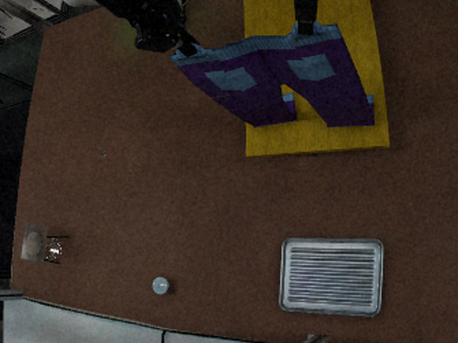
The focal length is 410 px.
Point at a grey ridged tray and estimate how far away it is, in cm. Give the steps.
Location: (328, 261)
Endpoints: (329, 314), (333, 237)
Size in the image = √((333 − 329)² + (314 − 237)²) = 77 px
Actual size ≈ 18.8 cm
Depth = focal length × actual size ÷ size in the image = 410 × 18.8 ÷ 77 = 100.1 cm
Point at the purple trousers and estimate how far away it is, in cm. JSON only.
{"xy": [321, 71], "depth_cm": 63.6}
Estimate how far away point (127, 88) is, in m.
1.37
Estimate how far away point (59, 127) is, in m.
1.52
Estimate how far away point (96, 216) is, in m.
1.36
